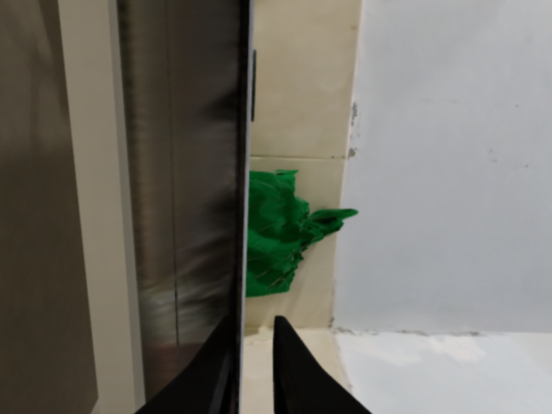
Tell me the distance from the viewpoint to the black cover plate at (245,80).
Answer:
6.0 cm
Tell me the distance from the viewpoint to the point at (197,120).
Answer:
12.7 cm
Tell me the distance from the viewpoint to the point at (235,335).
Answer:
15.3 cm
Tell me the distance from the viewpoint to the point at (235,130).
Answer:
12.9 cm
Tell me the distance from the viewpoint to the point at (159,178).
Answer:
13.2 cm
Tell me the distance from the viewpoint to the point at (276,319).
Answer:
10.5 cm
